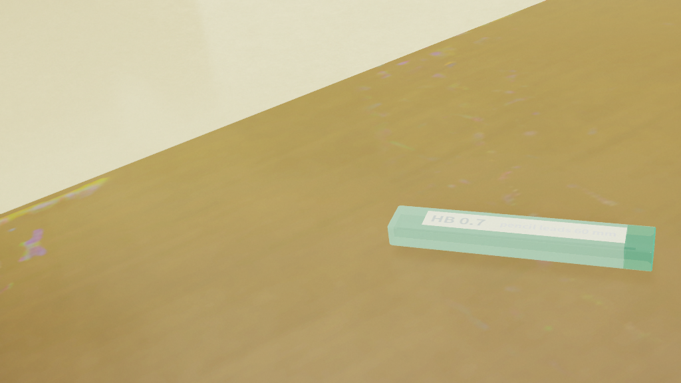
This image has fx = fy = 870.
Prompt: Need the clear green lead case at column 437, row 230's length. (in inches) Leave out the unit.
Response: 2.6

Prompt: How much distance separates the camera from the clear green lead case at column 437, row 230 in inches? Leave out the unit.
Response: 8.7

